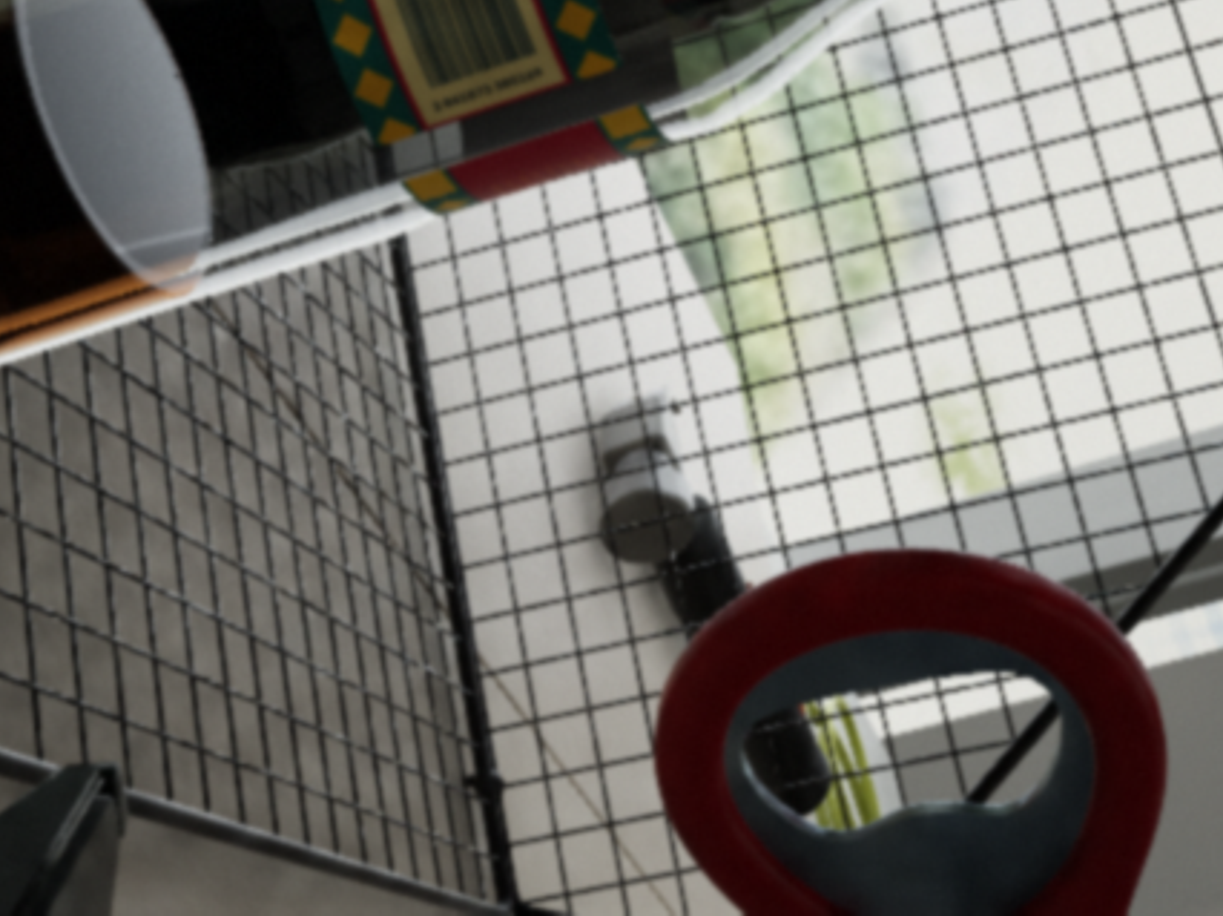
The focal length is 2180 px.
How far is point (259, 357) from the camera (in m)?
0.448
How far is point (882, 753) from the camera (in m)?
1.324
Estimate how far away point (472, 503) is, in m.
0.564
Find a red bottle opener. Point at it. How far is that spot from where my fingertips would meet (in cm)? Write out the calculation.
Where the fingertips would meet: pixel (723, 786), depth ≈ 14.7 cm
Red bottle opener: pixel (793, 650), depth ≈ 19.4 cm
Ahead = object depth − fingertip depth = 19.4 − 14.7 = 4.7 cm
Right of the fingertips ≈ 1.0 cm
Down from the fingertips ≈ -0.4 cm
Total distance = √(ahead² + right² + down²) = √(4.7² + 1.0² + (-0.4)²) = 4.8 cm
